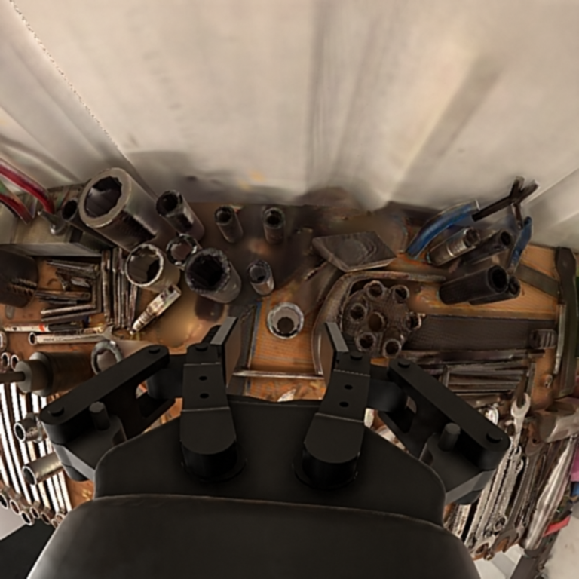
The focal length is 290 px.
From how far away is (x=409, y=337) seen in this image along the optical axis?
230 mm

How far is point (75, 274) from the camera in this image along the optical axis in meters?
0.236

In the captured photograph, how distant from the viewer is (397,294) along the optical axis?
224 millimetres

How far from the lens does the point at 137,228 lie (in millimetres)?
187

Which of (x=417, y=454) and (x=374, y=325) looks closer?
(x=417, y=454)

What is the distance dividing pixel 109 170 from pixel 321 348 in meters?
0.184

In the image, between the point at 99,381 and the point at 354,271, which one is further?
the point at 354,271

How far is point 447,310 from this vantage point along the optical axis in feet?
0.789

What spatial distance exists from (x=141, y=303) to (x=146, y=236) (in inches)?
2.68

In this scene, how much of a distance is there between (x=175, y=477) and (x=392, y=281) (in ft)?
0.756

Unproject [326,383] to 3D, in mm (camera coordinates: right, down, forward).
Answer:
(17, 43, 129)

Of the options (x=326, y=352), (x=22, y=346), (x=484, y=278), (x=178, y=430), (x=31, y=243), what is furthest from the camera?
(x=22, y=346)

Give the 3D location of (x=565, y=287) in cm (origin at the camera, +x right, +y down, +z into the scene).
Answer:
(33.0, -0.2, 23.6)

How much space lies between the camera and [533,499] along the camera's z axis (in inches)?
7.58

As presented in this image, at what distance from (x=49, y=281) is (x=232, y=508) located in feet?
1.102

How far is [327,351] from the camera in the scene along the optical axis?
0.131 m

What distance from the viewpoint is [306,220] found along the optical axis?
0.251m
